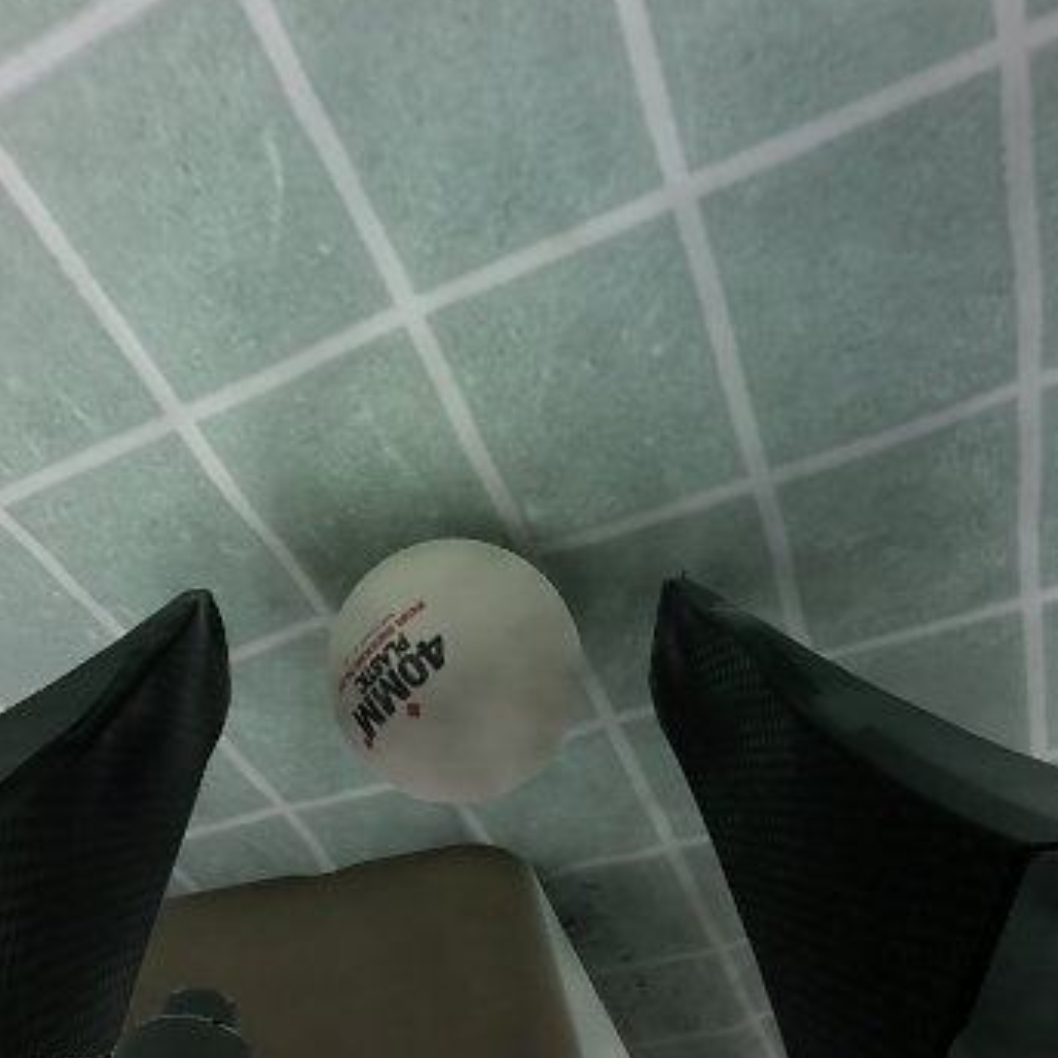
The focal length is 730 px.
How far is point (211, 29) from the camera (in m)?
0.086
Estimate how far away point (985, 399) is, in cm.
11.0
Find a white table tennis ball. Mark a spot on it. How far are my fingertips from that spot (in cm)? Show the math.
Where the fingertips would meet: pixel (449, 630), depth ≈ 11.8 cm
White table tennis ball: pixel (439, 689), depth ≈ 9.7 cm
Forward = object depth - fingertip depth = 9.7 - 11.8 = -2.1 cm
Right of the fingertips ≈ -0.2 cm
Down from the fingertips ≈ 0.4 cm
Total distance = √(forward² + right² + down²) = √((-2.1)² + (-0.2)² + 0.4²) = 2.1 cm
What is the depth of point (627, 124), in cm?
9.3
